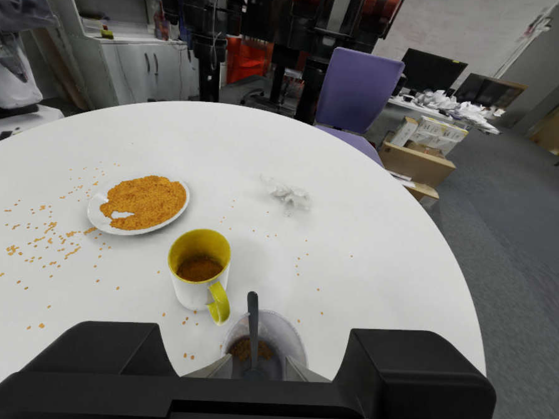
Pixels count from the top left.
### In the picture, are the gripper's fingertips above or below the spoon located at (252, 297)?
Below

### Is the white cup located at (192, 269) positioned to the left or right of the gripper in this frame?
Left

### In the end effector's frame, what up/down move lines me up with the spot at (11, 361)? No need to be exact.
4 inches down

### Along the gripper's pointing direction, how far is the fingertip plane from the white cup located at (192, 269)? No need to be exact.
7 inches

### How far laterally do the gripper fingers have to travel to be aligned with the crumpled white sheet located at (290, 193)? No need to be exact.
3 inches to the right

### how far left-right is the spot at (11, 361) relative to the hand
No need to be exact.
12 inches to the left

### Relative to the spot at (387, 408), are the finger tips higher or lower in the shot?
Higher

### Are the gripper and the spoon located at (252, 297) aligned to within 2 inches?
Yes

